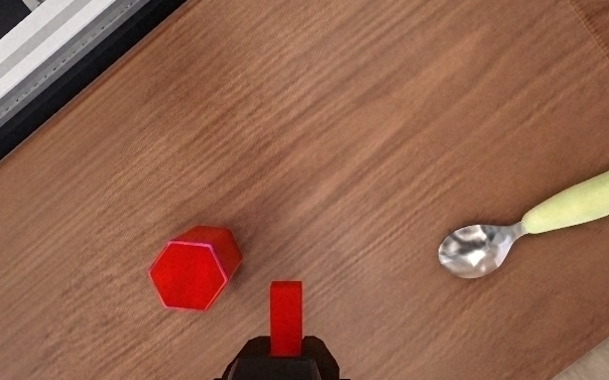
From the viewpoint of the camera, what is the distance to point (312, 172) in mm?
189

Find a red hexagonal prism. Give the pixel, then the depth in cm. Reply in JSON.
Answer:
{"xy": [208, 252], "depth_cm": 15.1}

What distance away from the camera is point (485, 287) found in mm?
196

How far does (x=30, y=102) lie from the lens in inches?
7.92

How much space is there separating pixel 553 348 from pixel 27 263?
13.82 inches

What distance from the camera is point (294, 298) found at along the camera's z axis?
0.153m

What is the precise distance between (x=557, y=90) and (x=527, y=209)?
7.7 centimetres

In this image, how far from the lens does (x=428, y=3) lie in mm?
183

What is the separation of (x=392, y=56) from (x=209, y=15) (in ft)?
0.376

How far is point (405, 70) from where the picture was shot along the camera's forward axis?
0.185 metres

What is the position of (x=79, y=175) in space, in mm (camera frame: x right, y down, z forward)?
(-142, -9, 188)

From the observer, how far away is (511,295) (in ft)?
0.644

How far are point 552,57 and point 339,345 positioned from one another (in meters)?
0.228

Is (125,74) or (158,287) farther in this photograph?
(125,74)

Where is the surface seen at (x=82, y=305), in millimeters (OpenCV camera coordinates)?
(-145, 76, 193)

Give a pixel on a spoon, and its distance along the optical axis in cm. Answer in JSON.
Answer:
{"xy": [592, 201], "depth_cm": 17.9}

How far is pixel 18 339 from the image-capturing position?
0.194m

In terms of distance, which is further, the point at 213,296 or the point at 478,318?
the point at 478,318
